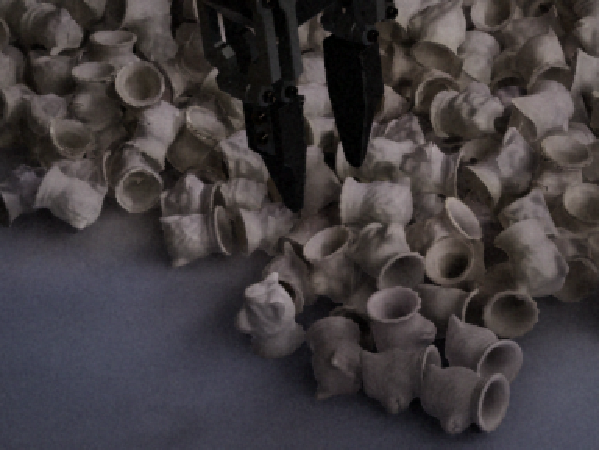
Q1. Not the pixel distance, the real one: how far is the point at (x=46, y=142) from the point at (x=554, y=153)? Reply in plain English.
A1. In the real scene, the point at (x=46, y=142) and the point at (x=554, y=153) are separated by 27.4 cm, point to point.

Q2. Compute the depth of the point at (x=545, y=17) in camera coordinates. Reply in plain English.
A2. The point at (x=545, y=17) sits 108.6 cm from the camera.

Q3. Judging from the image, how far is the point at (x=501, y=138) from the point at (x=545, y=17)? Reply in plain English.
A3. Measured point to point, the point at (x=501, y=138) and the point at (x=545, y=17) are 8.5 cm apart.

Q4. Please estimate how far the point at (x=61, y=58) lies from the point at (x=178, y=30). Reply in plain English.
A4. The point at (x=178, y=30) lies at a distance from the point at (x=61, y=58) of about 6.4 cm.

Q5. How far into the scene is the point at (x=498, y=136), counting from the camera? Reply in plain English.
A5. Along the camera's viewing axis, the point at (x=498, y=136) is 103.4 cm out.

